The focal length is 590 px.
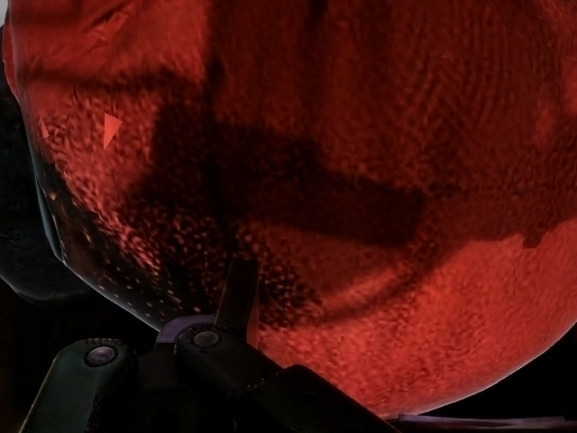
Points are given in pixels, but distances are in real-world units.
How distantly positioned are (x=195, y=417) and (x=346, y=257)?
0.327 feet

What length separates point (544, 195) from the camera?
0.629 feet

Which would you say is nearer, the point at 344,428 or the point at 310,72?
the point at 344,428

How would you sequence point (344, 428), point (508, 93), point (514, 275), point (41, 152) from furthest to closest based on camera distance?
point (41, 152)
point (514, 275)
point (508, 93)
point (344, 428)

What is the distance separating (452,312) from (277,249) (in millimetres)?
66

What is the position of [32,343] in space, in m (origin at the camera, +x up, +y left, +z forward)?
(-0.076, 0.153, 0.351)

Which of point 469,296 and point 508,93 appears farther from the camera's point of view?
point 469,296

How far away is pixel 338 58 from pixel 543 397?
0.961 ft

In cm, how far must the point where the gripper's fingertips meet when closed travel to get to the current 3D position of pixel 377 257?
2.9

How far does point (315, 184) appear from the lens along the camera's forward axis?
189mm

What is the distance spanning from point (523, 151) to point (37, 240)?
0.221 meters

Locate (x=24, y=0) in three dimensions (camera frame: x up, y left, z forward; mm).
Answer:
(87, 106, 235)

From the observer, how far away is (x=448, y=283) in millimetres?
201

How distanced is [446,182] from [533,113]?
3.4 cm

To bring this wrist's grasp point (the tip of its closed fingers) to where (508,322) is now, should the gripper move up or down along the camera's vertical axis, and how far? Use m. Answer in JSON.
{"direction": "down", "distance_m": 0.023}

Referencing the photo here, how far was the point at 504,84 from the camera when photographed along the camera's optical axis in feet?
0.588

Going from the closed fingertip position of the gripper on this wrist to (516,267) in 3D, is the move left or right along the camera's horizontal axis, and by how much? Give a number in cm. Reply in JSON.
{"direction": "right", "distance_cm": 4.3}

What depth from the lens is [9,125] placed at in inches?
10.40

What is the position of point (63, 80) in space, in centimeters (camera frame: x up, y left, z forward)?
(4.9, 8.2, 21.3)

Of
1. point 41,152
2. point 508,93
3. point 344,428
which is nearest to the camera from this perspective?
point 344,428

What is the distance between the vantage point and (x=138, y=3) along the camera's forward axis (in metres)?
0.196

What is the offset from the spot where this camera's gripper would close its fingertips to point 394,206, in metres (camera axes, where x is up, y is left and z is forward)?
(0.019, 0.001, 0.018)

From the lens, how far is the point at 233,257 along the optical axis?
0.206 m

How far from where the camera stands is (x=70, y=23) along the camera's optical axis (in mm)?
214

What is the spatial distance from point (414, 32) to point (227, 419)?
0.122 m

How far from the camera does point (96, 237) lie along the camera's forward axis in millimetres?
226
